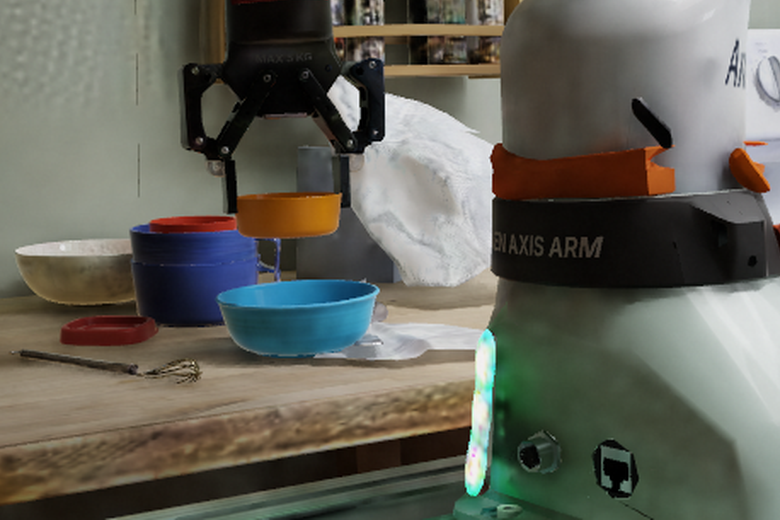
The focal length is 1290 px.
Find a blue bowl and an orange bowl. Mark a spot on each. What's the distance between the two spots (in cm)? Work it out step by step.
Blue bowl: pixel (263, 331), depth ~ 87.3 cm
Orange bowl: pixel (297, 207), depth ~ 86.1 cm
Offset across the image ~ 8.8 cm
Depth offset = 87.3 - 86.1 = 1.2 cm
Distance = sqrt(offset across the image**2 + depth offset**2) = sqrt(8.8**2 + 1.2**2) = 8.9 cm
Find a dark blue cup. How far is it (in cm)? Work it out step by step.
Pixel: (142, 246)
Edge pixels: (129, 237), (279, 258)
Apparent size = sqrt((279 - 129)**2 + (258 - 237)**2) = 151 px
Real size ~ 12.2 cm
Distance from the camera = focal length * real size / apparent size = 1290 * 12.2 / 151 = 104.2 cm
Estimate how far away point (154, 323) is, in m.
0.997
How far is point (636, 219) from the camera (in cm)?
52.5
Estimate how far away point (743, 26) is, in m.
0.558
